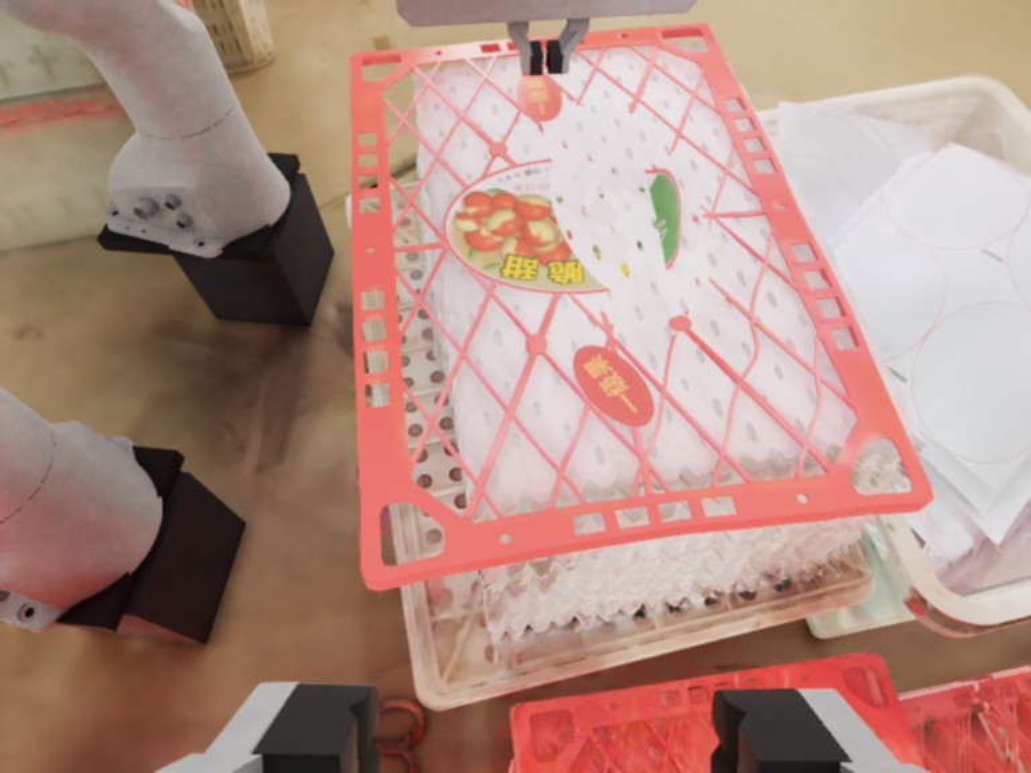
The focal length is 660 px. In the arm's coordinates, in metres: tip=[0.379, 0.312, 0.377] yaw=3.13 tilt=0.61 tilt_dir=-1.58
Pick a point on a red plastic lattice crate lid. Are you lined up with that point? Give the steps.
Red plastic lattice crate lid: at (395, 485)
Where the gripper would land if lowered straight down: (534, 766)
Offset right in the picture ≈ -0.070 m
Offset up in the picture ≈ 0.123 m
Picture right, in the arm's axes = (cos(yaw), sin(yaw)) = (cos(3.13), sin(3.13)) = (-1.000, 0.012)
Picture up, in the arm's axes = (-sin(yaw), cos(yaw)) = (-0.012, -1.000)
Move = offset right · picture right + offset up · picture up = -0.070 · (-1.000, 0.012) + 0.123 · (-0.012, -1.000) = (0.069, -0.124) m
New position = tip + move = (0.379, 0.312) + (0.069, -0.124) = (0.448, 0.188) m
Distance to move = √(0.069² + (-0.124)²) = 0.142 m
Lined up (within 0.02 m)? 0.142 ≥ 0.02, so no
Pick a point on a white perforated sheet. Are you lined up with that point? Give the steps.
White perforated sheet: at (696, 180)
Where the gripper would land if lowered straight down: (534, 766)
Offset right in the picture ≈ 0.112 m
Offset up in the picture ≈ 0.346 m
Picture right, in the arm's axes = (cos(yaw), sin(yaw)) = (cos(3.13), sin(3.13)) = (-1.000, 0.012)
Picture up, in the arm's axes = (-sin(yaw), cos(yaw)) = (-0.012, -1.000)
Move = offset right · picture right + offset up · picture up = 0.112 · (-1.000, 0.012) + 0.346 · (-0.012, -1.000) = (-0.116, -0.345) m
New position = tip + move = (0.379, 0.312) + (-0.116, -0.345) = (0.263, -0.033) m
Distance to move = √((-0.116)² + (-0.345)²) = 0.364 m
Lined up (within 0.02 m)? 0.364 ≥ 0.02, so no
